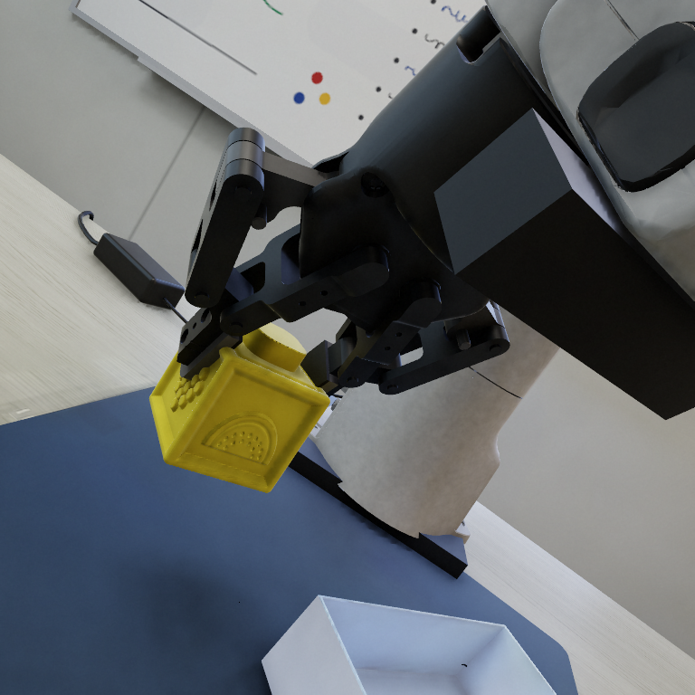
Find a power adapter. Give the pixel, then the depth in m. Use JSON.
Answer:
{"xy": [134, 264], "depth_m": 0.629}

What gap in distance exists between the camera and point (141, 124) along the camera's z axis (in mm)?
1731

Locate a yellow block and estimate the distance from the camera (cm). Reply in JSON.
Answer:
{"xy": [265, 377], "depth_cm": 22.9}

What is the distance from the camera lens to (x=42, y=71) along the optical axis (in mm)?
1791

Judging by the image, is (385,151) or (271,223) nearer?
(385,151)

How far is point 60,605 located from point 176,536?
8.5cm

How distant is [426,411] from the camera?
465 millimetres

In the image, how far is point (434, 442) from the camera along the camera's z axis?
0.465m

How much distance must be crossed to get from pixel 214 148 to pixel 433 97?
5.458ft

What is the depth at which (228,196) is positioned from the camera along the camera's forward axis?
17.1 centimetres

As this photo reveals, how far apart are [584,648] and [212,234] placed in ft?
1.683

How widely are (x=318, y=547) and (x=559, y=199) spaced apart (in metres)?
0.345

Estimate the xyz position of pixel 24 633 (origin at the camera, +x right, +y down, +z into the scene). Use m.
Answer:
(-0.121, 0.108, 0.219)

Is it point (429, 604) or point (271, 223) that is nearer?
point (429, 604)

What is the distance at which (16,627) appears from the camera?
0.719 feet

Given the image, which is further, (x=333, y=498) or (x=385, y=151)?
(x=333, y=498)

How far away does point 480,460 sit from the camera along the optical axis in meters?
0.489

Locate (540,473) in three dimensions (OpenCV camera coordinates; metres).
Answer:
(0.514, 0.336, 1.550)

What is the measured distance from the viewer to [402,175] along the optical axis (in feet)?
0.529
